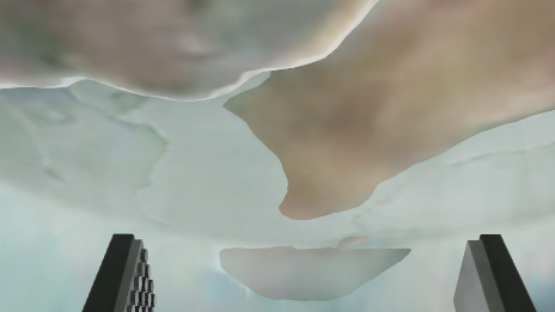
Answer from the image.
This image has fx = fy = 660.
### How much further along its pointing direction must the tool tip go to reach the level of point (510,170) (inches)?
0.4

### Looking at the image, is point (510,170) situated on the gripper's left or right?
right

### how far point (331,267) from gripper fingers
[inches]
1.6

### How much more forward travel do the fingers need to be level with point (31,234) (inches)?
0.5

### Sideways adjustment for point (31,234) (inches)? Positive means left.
+2.8

